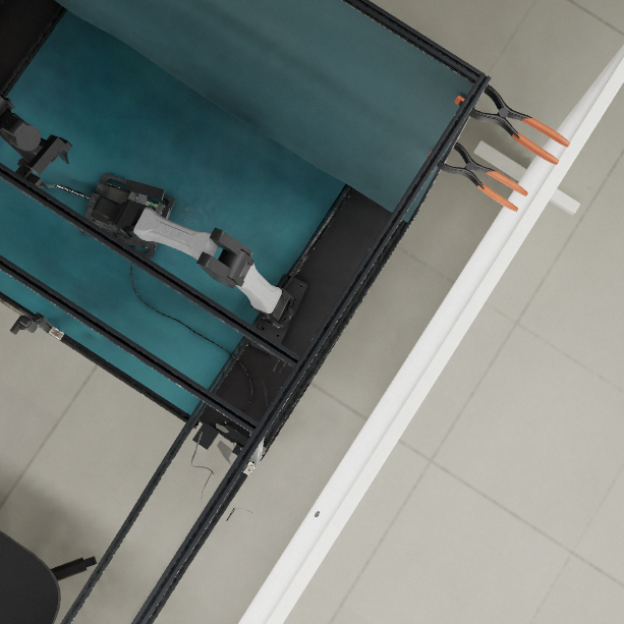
> Tell me the distance from the viewpoint to the spot at <477, 393>.
around 4.1 metres
> How far away from the viewer does the spot at <331, 222> sit?
around 3.3 metres
> Which is the more faraway one, the spot at <168, 52> or the spot at <139, 420>?
the spot at <139, 420>
